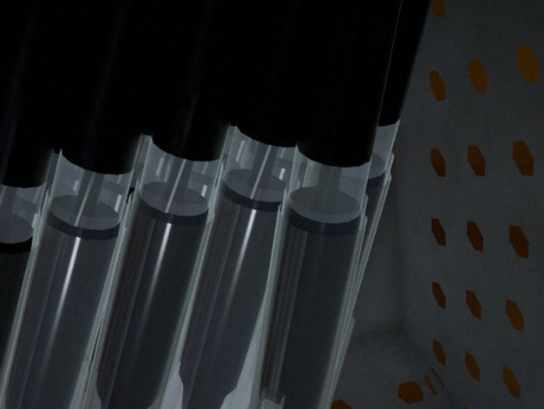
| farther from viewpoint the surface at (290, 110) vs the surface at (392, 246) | surface at (392, 246) |
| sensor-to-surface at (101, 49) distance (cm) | 11.4 |
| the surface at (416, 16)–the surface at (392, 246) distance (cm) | 7.6 |
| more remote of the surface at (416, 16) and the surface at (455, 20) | surface at (455, 20) |
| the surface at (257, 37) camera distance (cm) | 12.5 |
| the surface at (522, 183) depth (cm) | 13.3 |
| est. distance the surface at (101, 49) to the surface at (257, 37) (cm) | 2.2 |
